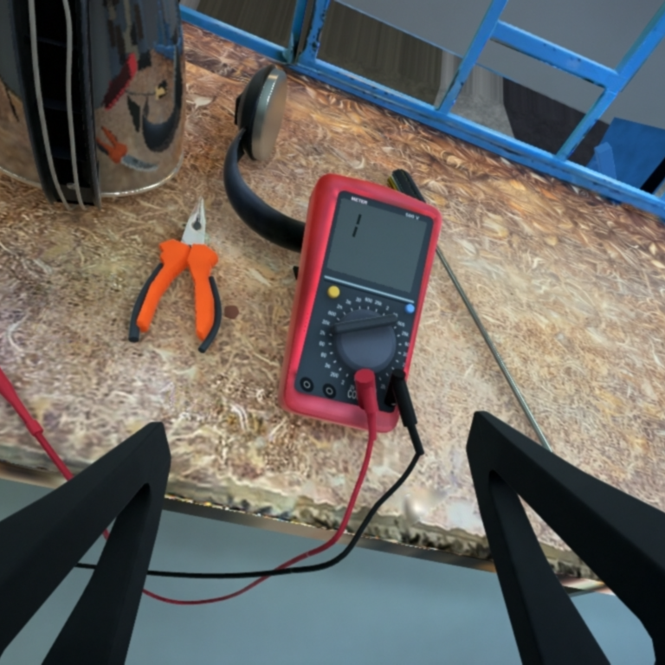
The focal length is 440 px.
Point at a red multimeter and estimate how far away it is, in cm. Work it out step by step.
Pixel: (367, 316)
Opposite edges: (328, 422), (380, 184)
Apparent size = √((380 − 328)² + (422 − 184)²) = 244 px
Real size ≈ 16.9 cm
Distance from the camera = focal length × real size / apparent size = 440 × 16.9 / 244 = 30.5 cm
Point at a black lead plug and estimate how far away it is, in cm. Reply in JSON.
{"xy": [392, 397], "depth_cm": 27.9}
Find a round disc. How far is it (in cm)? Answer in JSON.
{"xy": [265, 93], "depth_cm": 41.1}
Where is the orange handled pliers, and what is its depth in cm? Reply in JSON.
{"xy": [202, 262], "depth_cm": 34.3}
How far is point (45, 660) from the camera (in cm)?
8.3
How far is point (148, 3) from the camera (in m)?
0.285
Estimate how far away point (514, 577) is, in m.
0.092
